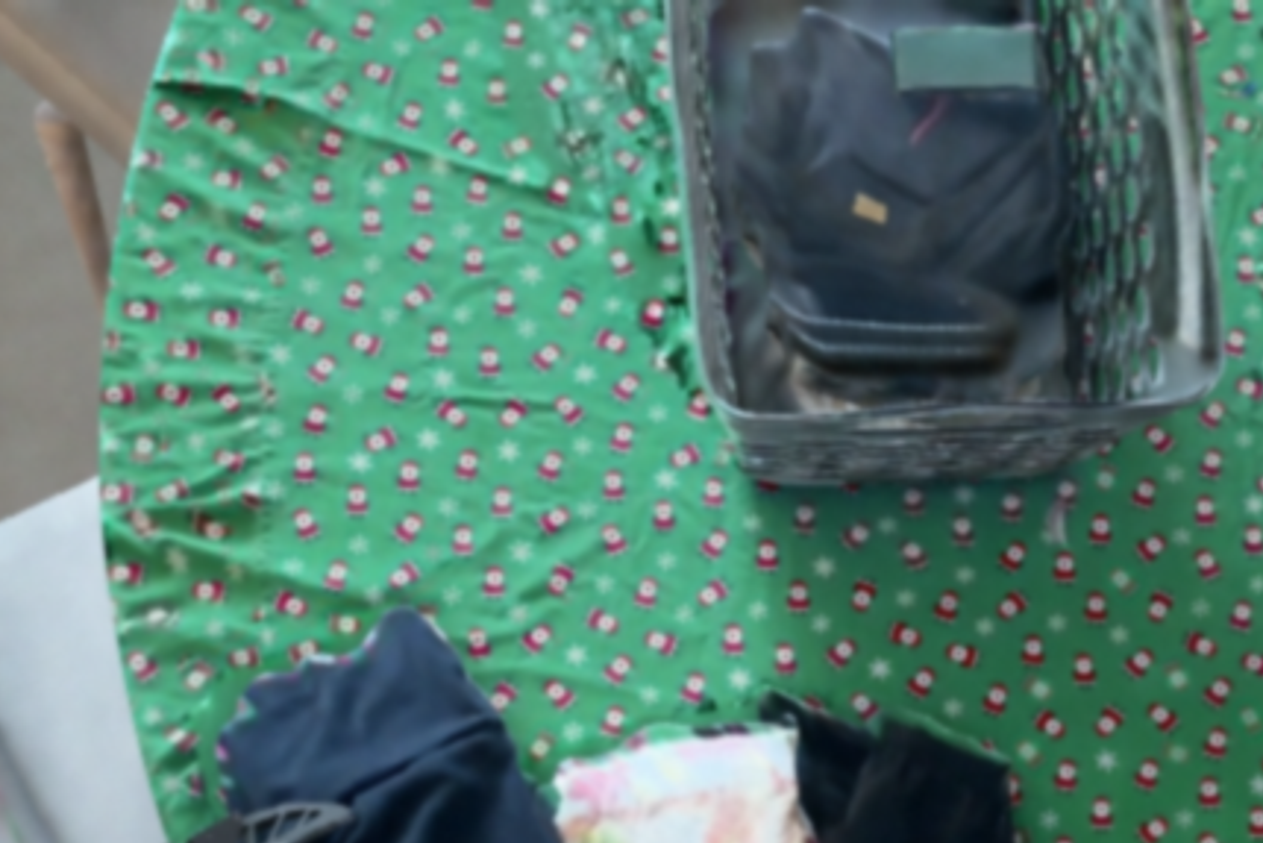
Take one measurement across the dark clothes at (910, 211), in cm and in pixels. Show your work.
Physical span: about 22.6 cm
Edges: (737, 211), (1075, 211)
Apparent span = 1075 - 737 = 338 px
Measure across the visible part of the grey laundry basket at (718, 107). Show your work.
Physical span: about 32.8 cm
Edges: (684, 250), (1212, 210)
Apparent span = sqrt((1212 - 684)^2 + (250 - 210)^2) = 530 px
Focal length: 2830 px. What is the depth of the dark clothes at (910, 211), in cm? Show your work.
Distance = focal length * physical span / apparent span = 2830 * 22.6 / 338 = 189.2 cm
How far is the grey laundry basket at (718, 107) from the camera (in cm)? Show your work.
Distance = focal length * physical span / apparent span = 2830 * 32.8 / 530 = 175.1 cm
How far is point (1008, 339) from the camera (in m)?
1.832
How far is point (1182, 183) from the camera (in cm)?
177.0
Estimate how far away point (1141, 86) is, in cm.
181.6
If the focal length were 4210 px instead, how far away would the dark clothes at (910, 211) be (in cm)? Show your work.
Distance = focal length * physical span / apparent span = 4210 * 22.6 / 338 = 281.5 cm
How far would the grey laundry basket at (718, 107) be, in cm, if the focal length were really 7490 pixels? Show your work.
Distance = focal length * physical span / apparent span = 7490 * 32.8 / 530 = 463.5 cm
